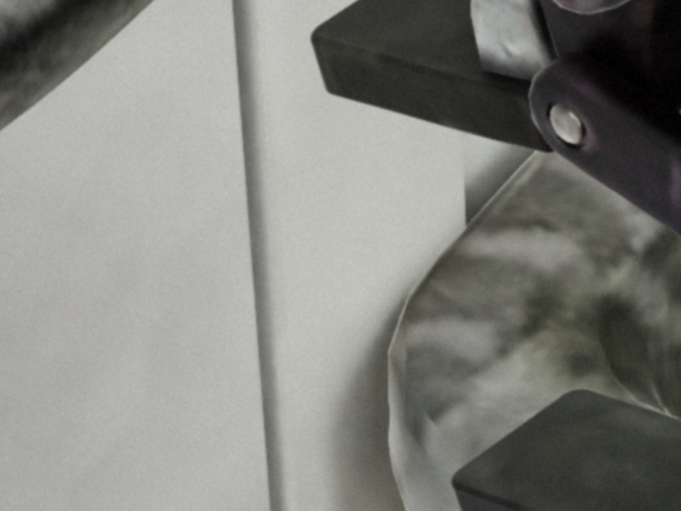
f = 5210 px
Prompt: Does the surface at (x=8, y=289) sit beyond the 100 centimetres mark from the camera?
1: No 2: Yes
Response: 1: No

Prompt: How far away does the surface at (x=238, y=46) sit from the point where this was shot?
1: 178.4 centimetres 2: 122.9 centimetres 3: 84.6 centimetres
Response: 3: 84.6 centimetres

Prompt: What's the camera's distance to the surface at (x=496, y=279)?
1: 58.2 centimetres 2: 37.2 centimetres 3: 142.8 centimetres 4: 91.2 centimetres
Response: 4: 91.2 centimetres

Prompt: How far does the surface at (x=496, y=279) sit from the surface at (x=81, y=256)?
1: 2.3 centimetres 2: 22.7 centimetres 3: 10.6 centimetres 4: 4.9 centimetres
Response: 3: 10.6 centimetres

Prompt: The surface at (x=238, y=46) and the surface at (x=8, y=289): distance?
1: 13.6 centimetres 2: 9.0 centimetres 3: 6.0 centimetres 4: 20.6 centimetres
Response: 3: 6.0 centimetres

Prompt: How far is the surface at (x=224, y=127) from where the picture was taken?
1: 11.6 centimetres 2: 84.8 centimetres 3: 43.7 centimetres 4: 22.5 centimetres
Response: 2: 84.8 centimetres

Prompt: Can you tell how far the surface at (x=256, y=435) is from the camera?
1: 41.4 centimetres 2: 89.9 centimetres 3: 61.0 centimetres
Response: 2: 89.9 centimetres

Prompt: What's the as-the-crow-flies distance from the surface at (x=38, y=303) to the surface at (x=224, y=127)?
1: 11.1 centimetres 2: 17.3 centimetres 3: 4.5 centimetres 4: 7.1 centimetres
Response: 3: 4.5 centimetres

